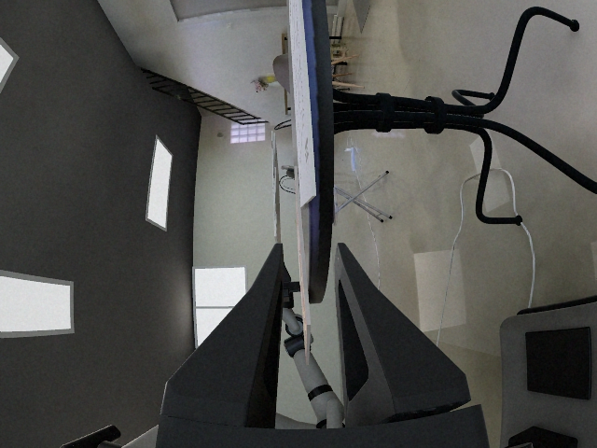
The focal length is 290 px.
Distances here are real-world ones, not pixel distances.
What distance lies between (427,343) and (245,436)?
47 millimetres

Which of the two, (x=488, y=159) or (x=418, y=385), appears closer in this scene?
(x=418, y=385)

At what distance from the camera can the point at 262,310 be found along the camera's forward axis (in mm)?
76

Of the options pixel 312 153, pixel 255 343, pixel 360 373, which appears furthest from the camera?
pixel 312 153

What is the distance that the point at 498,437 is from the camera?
0.688m

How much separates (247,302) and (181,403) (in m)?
0.036

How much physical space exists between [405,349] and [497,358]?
3.736 ft

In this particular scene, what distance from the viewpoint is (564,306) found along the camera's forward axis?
0.450m

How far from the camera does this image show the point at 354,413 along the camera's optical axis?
0.080 meters

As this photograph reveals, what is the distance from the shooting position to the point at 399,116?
0.503 meters

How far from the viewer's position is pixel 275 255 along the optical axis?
0.106 metres

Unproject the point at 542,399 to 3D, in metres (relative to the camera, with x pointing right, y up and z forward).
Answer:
(0.550, -0.394, 0.392)

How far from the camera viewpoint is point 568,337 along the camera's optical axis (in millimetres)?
356

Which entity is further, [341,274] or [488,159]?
[488,159]

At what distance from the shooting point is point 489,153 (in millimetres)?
581

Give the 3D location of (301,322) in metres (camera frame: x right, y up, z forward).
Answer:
(0.009, -0.264, 0.739)

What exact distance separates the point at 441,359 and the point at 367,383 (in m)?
0.021
